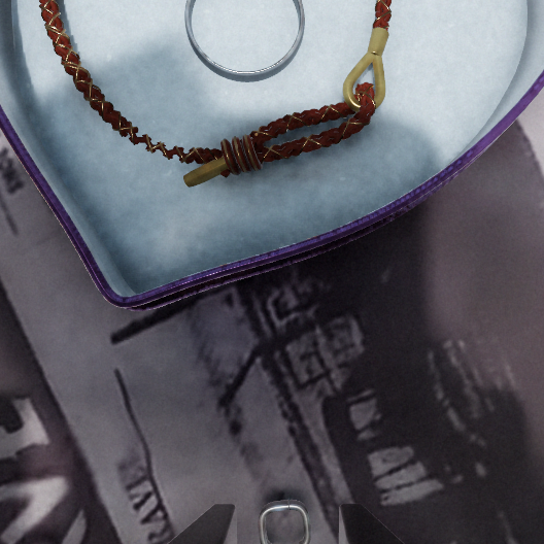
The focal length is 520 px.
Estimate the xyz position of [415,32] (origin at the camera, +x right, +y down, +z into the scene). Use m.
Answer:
(0.027, -0.045, 0.097)

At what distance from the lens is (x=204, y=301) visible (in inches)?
4.58

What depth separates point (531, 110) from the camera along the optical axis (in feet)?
0.383

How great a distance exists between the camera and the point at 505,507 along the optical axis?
108 mm

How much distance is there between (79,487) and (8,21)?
0.307 feet

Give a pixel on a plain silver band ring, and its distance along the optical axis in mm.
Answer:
(240, 76), 93 mm

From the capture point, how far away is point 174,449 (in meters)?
0.111

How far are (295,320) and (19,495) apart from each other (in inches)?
2.61

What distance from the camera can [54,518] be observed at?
0.363 feet

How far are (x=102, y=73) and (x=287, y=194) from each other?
0.129 ft

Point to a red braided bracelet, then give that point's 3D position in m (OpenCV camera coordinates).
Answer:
[230,160], at (-0.007, -0.019, 0.091)

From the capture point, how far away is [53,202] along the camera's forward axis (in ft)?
0.263

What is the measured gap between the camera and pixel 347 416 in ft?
0.362

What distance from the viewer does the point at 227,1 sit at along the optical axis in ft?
0.312

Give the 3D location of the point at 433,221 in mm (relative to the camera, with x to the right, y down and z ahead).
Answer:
(37, -12, 118)

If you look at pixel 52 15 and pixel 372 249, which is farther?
pixel 372 249

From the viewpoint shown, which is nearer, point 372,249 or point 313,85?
point 313,85

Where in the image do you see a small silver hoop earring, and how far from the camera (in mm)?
(262, 527), 108 mm

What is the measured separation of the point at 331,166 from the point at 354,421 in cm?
5.3
